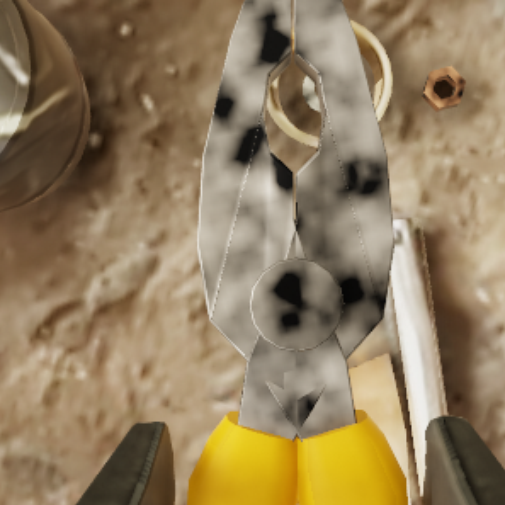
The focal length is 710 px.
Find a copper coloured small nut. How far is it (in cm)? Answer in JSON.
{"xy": [458, 92], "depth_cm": 24.9}
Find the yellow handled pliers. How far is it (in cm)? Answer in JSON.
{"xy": [335, 465], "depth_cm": 9.9}
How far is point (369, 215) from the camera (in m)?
0.097
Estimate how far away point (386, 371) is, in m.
0.260
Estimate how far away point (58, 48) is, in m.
0.214
